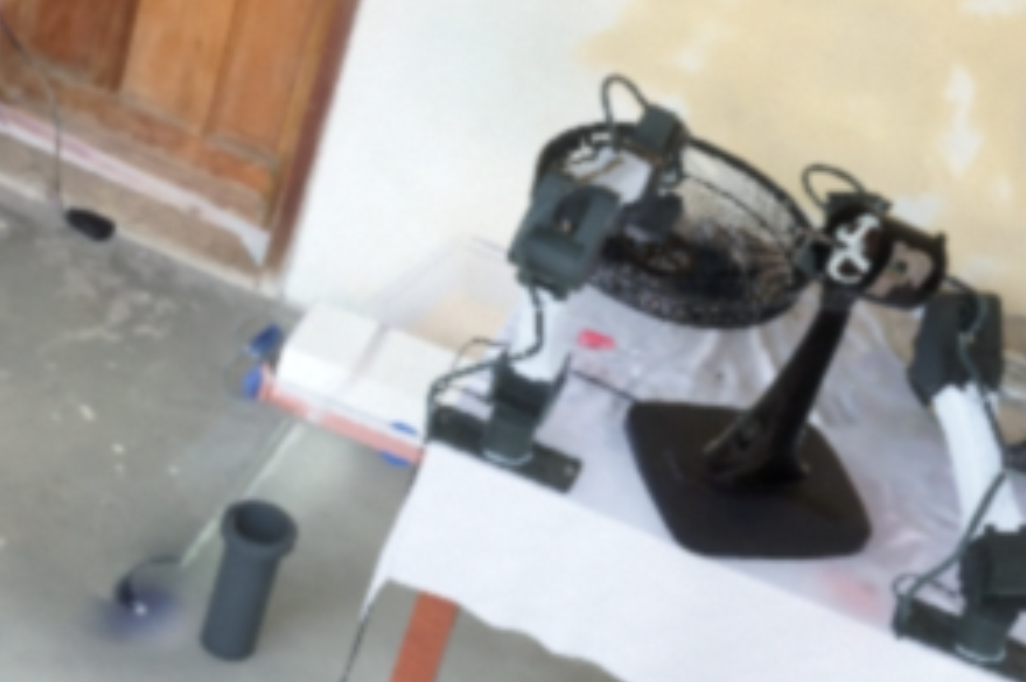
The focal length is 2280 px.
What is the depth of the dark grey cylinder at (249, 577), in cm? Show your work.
True size ~ 27.3 cm
Edge pixels: (234, 660), (264, 500)
Size in the image = sqrt((264 - 234)**2 + (660 - 500)**2) = 163 px
Depth = focal length * true size / size in the image = 2280 * 27.3 / 163 = 381.9 cm
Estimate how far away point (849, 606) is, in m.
2.826
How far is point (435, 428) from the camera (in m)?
2.952
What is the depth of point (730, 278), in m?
3.350
